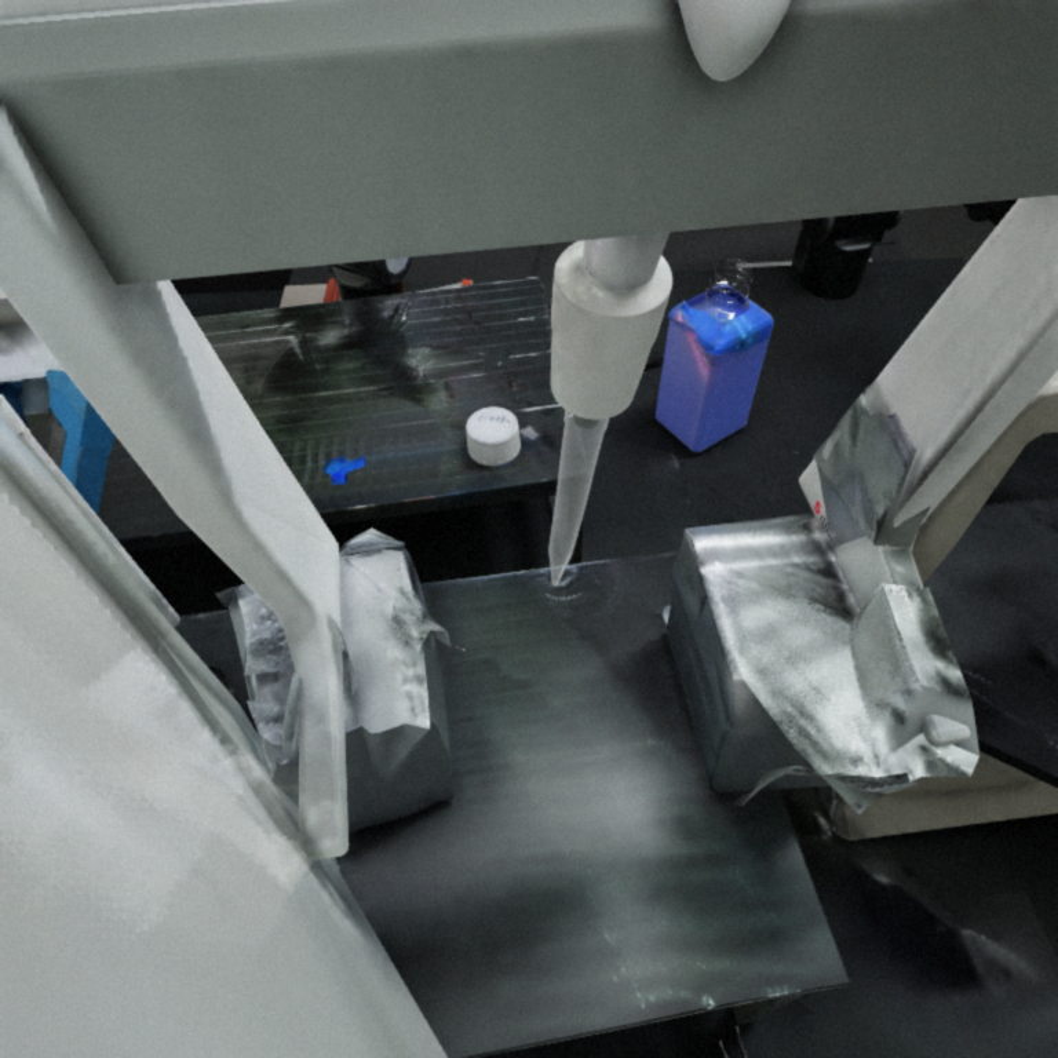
Prompt: How long does the blue bottle @ (728, 365) measure from end to end? Report lengths in metres.
Response: 0.185m.

Prompt: The white bottle cap @ (495, 426) — depth? Report lengths in metres.
Response: 0.562m.

Prompt: Wider than 0.02m? I mean the white bottle cap @ (495, 426).
Response: Yes.

Prompt: 0.05m of clearance, enough for the blue bottle @ (728, 365)?
Response: No.

Prompt: How far off is the blue bottle @ (728, 365) from whoever took this picture? Report lengths in metres.
Response: 0.691m.

Prompt: how far away is the white pipette @ (593, 298) from the camera in this shot
Report lengths in metres.
Response: 0.231m.

